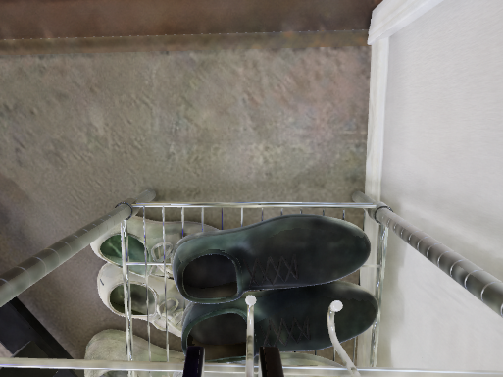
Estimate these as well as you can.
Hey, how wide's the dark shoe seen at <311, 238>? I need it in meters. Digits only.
0.099
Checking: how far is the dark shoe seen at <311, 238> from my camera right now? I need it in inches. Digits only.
21.2
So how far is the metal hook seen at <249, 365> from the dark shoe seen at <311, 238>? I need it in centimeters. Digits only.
37.4
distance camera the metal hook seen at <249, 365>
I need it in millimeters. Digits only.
178
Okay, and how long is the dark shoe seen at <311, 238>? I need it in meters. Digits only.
0.273
